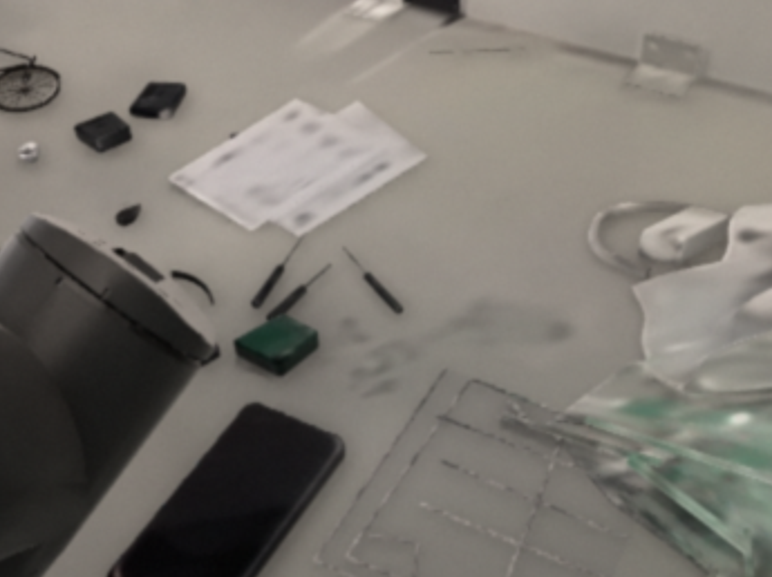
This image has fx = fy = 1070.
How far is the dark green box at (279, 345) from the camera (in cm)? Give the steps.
Real size ~ 4.9 cm
Edge pixels: (250, 362), (310, 328)
Apparent size = sqrt((310 - 250)**2 + (362 - 328)**2) = 69 px
Depth = focal length * real size / apparent size = 1070 * 4.9 / 69 = 76.0 cm
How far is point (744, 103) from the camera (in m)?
0.907
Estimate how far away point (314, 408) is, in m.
0.730
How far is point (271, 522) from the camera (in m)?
0.656
